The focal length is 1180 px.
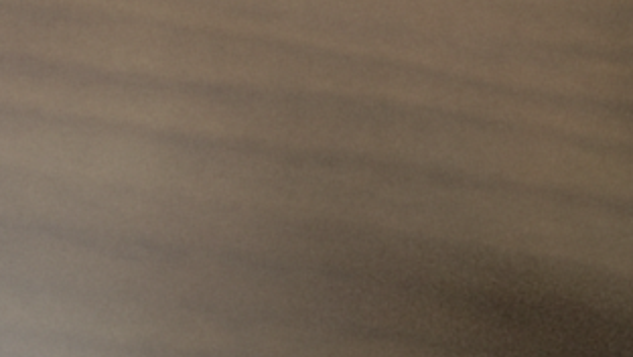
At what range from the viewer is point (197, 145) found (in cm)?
15.8

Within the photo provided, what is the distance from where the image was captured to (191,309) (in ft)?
0.512

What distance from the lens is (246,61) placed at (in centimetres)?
16.0

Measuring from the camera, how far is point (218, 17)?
16.0 cm

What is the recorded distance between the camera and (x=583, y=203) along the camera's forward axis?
0.160 metres

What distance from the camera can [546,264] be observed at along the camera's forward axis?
15.8cm

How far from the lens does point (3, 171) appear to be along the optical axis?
6.18 inches

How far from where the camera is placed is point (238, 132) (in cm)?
15.9
